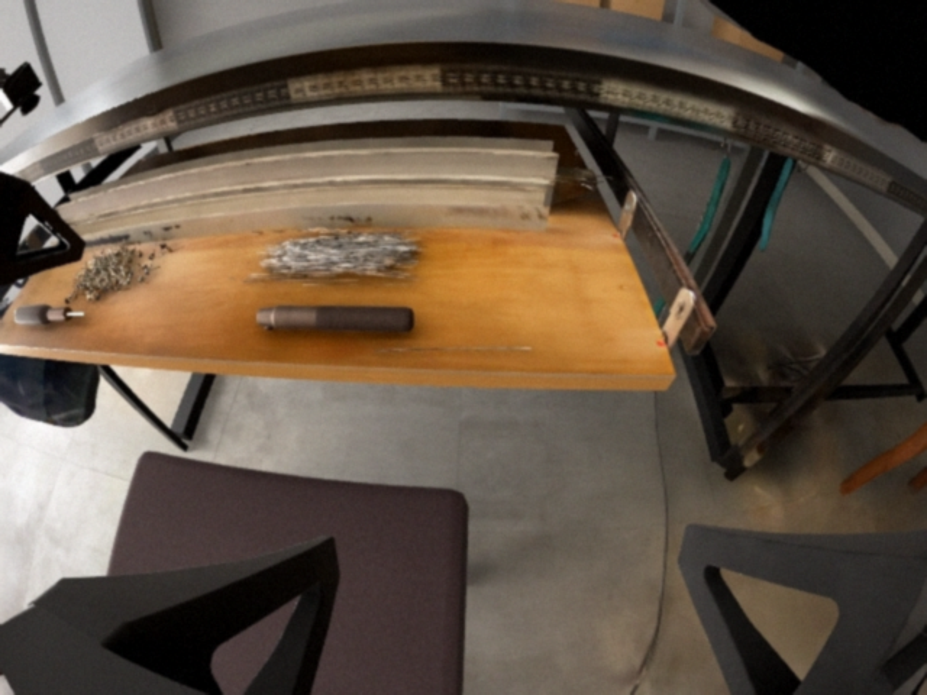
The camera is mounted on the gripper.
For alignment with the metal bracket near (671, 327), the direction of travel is right.
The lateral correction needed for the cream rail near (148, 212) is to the left.
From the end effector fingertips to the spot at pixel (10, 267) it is 32 centimetres.
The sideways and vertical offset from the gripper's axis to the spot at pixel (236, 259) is 18 centimetres to the left and 10 centimetres up.
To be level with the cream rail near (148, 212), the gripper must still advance 20 centimetres.
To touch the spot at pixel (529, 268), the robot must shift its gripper 3 centimetres to the right, 9 centimetres up and 16 centimetres forward.
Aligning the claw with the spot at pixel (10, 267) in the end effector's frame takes 29 centimetres to the left and 10 centimetres up.
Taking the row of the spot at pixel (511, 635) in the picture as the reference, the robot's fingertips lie above it.
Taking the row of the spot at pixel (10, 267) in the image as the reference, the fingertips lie below it.
